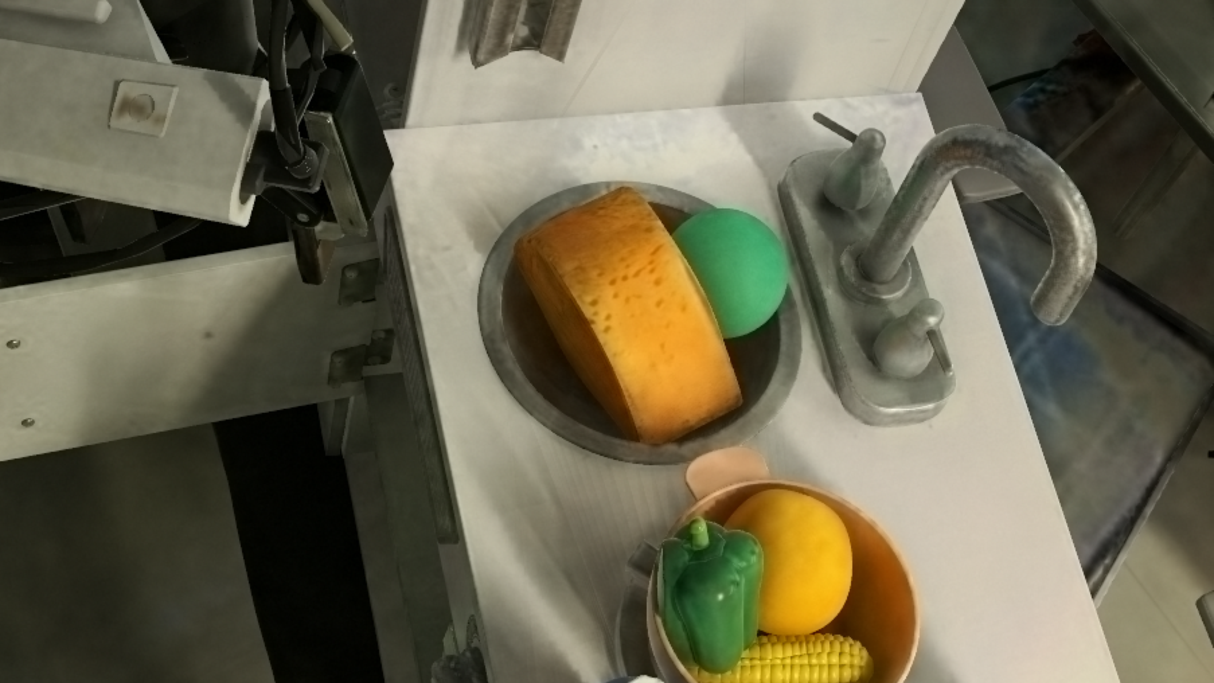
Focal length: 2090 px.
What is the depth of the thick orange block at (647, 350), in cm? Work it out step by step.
Actual size ≈ 12.5 cm
Opposite edges: (574, 209), (690, 431)
Size in pixels = sqrt((690 - 574)^2 + (431 - 209)^2) = 250 px
Depth = focal length * actual size / size in pixels = 2090 * 12.5 / 250 = 104.5 cm
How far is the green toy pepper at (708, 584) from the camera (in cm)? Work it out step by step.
Actual size ≈ 6.2 cm
Opposite edges: (701, 668), (714, 523)
Size in pixels = sqrt((714 - 701)^2 + (668 - 523)^2) = 146 px
Depth = focal length * actual size / size in pixels = 2090 * 6.2 / 146 = 88.8 cm
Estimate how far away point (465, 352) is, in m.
1.024
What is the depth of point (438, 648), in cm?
124.2
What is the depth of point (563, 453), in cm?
100.9
